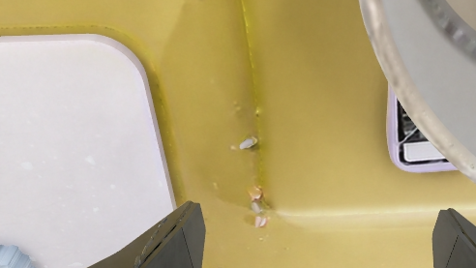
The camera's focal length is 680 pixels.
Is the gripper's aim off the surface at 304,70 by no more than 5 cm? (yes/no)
No
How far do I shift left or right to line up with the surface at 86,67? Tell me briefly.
About 11.6 cm left.
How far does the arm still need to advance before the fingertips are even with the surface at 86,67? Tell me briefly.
About 15.6 cm, forward only.
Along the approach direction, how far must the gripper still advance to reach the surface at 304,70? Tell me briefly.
About 16.2 cm, forward only.
